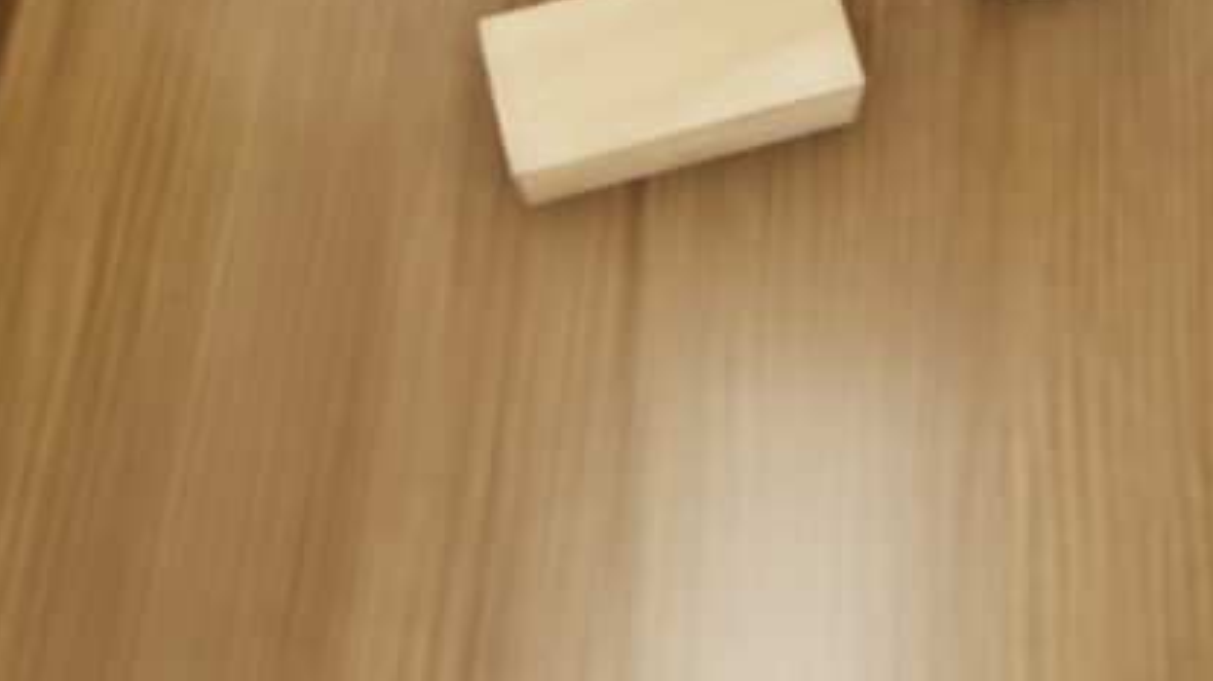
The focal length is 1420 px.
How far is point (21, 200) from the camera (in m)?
0.24
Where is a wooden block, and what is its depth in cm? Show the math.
Position in the image: (662, 86)
Opposite edges: (497, 114), (848, 26)
Apparent size = √((848 - 497)² + (114 - 26)²) = 362 px
Real size ≈ 6.0 cm
Depth = focal length × real size / apparent size = 1420 × 6.0 / 362 = 23.5 cm
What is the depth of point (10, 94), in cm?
25.1
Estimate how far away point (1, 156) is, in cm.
24.7
